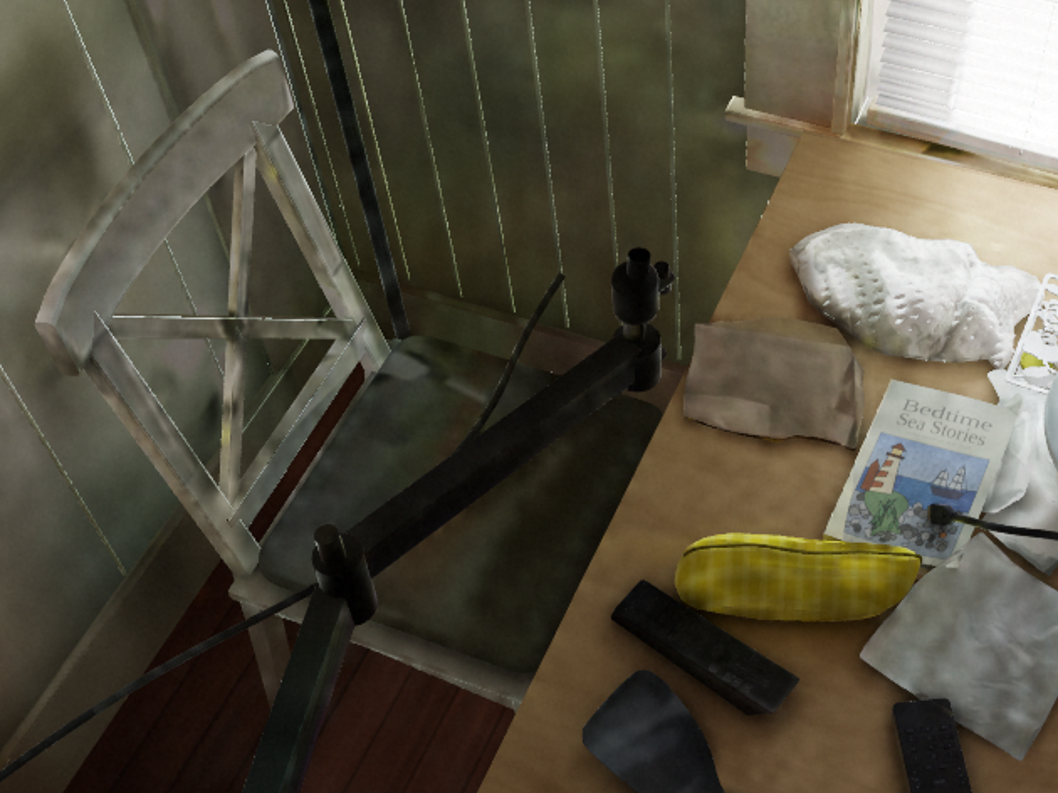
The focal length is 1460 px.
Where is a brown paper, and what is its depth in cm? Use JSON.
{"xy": [771, 362], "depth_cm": 149.3}
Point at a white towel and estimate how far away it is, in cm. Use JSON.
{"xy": [885, 299], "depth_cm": 149.2}
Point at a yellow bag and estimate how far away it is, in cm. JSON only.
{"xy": [717, 583], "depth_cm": 129.1}
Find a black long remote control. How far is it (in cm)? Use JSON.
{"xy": [942, 761], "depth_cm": 120.4}
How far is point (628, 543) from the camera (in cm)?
137.2
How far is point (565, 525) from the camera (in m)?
1.683
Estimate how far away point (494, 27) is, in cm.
187.7
